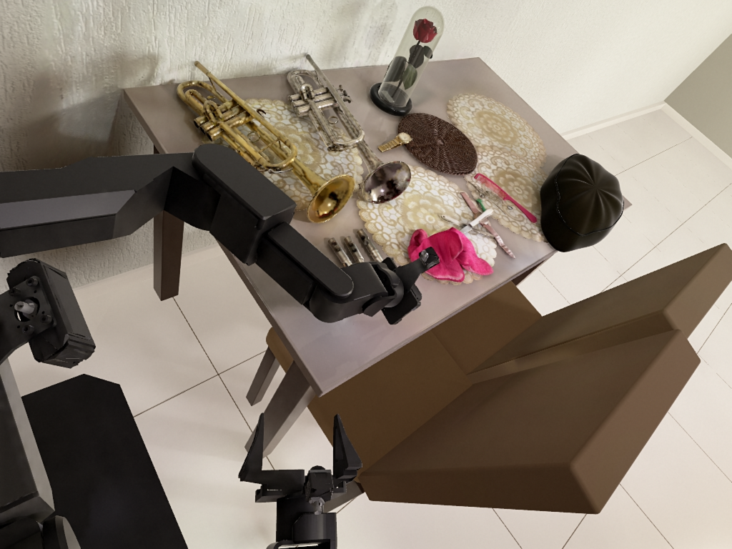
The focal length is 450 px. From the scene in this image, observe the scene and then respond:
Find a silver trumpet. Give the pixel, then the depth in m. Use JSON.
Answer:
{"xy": [398, 180], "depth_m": 1.041}

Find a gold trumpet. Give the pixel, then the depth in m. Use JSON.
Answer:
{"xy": [323, 204], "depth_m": 0.947}

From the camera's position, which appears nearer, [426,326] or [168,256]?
[426,326]

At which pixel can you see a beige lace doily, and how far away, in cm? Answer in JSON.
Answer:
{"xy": [505, 164], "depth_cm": 135.4}

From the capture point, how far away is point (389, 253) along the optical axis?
38.42 inches

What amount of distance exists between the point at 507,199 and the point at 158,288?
1140 millimetres

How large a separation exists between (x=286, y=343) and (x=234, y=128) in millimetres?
482

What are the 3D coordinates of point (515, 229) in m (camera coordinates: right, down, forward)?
(0.394, -0.119, 1.191)

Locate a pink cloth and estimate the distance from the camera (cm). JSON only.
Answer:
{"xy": [464, 254], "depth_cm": 102.2}

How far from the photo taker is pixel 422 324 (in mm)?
901

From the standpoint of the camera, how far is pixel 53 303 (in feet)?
1.20

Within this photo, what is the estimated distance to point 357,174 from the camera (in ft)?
3.56

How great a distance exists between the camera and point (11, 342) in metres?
0.35

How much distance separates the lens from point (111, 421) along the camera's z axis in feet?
3.55

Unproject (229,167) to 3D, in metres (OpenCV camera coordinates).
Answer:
(-0.203, -0.159, 0.675)

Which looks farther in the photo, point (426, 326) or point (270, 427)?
point (270, 427)

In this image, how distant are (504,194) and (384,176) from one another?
0.40 metres

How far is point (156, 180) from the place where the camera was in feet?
2.06

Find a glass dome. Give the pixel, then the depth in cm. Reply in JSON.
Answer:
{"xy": [401, 112], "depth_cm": 128.6}

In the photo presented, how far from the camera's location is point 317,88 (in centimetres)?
123.0

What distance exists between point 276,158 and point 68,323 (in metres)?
0.71

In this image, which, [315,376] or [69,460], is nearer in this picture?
[315,376]
